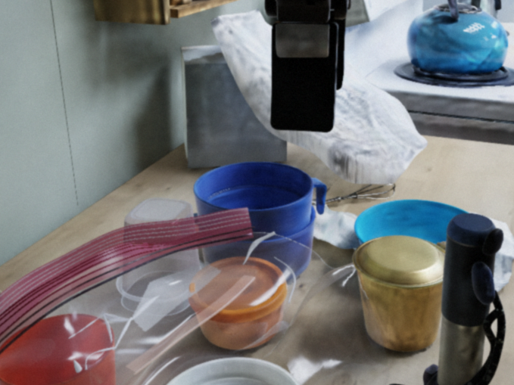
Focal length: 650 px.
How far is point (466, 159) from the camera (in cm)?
84.1
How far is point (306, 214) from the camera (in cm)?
56.7
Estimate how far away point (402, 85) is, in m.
1.170
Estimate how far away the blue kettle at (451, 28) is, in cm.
119.8
